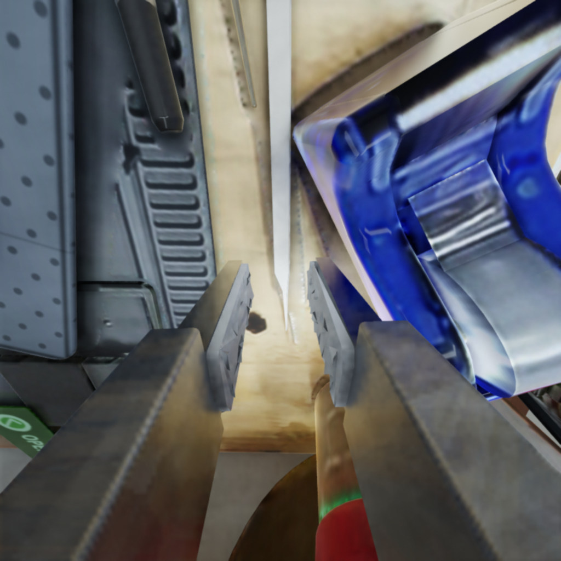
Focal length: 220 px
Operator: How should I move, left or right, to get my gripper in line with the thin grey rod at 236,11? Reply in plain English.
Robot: Relative to the gripper, the thin grey rod at 236,11 is on the left.
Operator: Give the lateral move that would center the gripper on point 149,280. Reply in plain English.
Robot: Lining my fingers up with point 149,280 takes a sideways move of 5 centimeters to the left.
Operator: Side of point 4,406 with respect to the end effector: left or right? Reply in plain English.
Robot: Aligning the TCP with point 4,406 requires a shift to the left.
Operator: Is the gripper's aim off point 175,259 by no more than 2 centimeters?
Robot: no
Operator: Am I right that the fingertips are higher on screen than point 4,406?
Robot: Yes.
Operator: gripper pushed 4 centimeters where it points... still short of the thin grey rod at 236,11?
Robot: no
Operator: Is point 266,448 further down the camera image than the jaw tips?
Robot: Yes.
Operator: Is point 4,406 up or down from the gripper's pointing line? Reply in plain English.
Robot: To aim directly at point 4,406, the end effector must shift, in its own frame, down.
